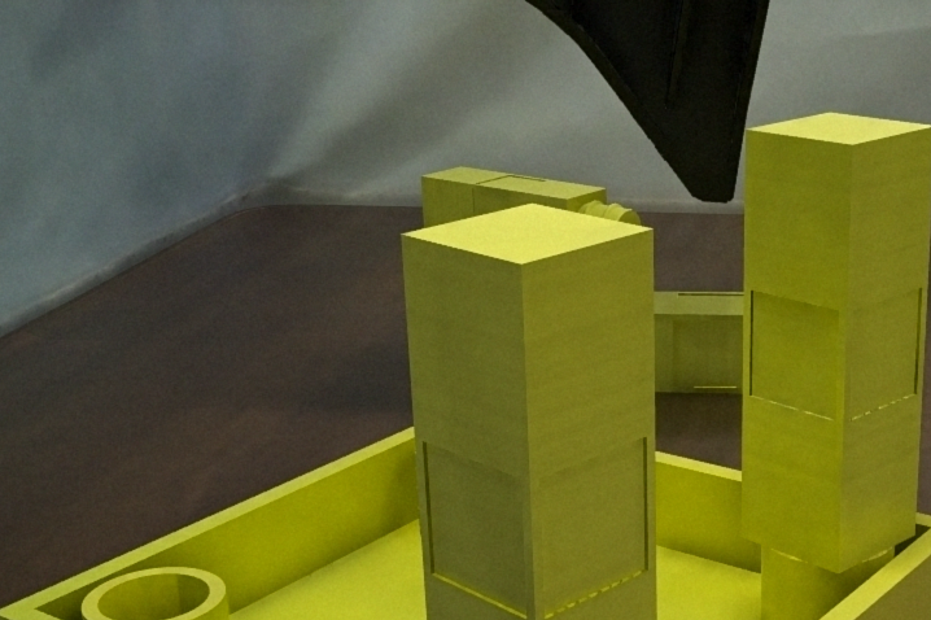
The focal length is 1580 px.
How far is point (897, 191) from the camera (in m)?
0.34
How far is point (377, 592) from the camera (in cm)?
41.6
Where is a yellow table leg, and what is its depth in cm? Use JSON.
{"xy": [856, 503], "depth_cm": 36.1}
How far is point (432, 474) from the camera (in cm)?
27.6
